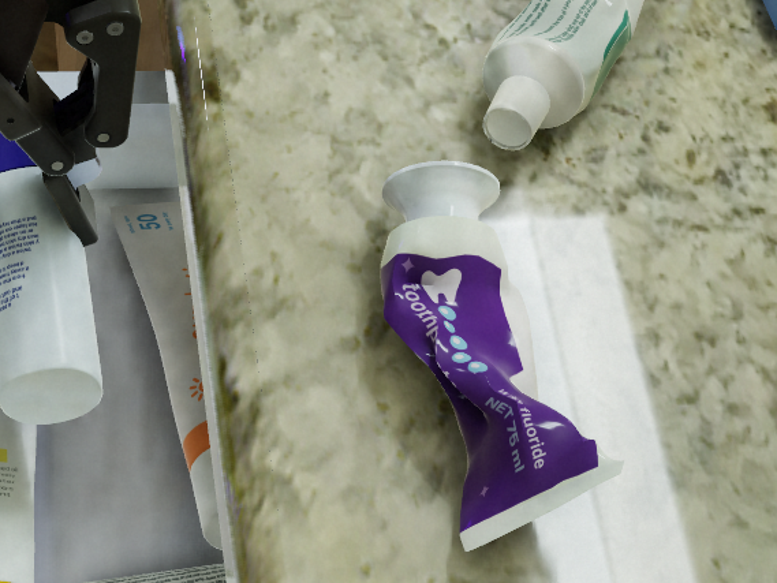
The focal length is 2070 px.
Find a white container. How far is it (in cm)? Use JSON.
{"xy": [62, 369], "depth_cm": 66.9}
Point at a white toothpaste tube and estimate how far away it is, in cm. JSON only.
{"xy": [563, 32], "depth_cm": 69.3}
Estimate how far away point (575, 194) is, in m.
0.70
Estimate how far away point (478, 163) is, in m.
0.70
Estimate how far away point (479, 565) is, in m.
0.61
